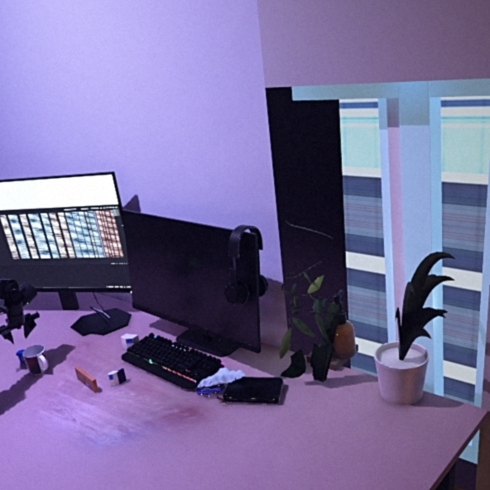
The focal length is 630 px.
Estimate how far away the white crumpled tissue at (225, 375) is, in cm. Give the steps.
True size ≈ 12.2 cm
Edges: (203, 379), (243, 372)
Size in pixels = √((243 - 203)² + (379 - 372)²) = 41 px
Depth = focal length · true size / size in pixels = 630 · 12.2 / 41 = 187.5 cm
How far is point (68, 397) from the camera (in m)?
1.998
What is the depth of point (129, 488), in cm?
157.7
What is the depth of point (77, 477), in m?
1.649
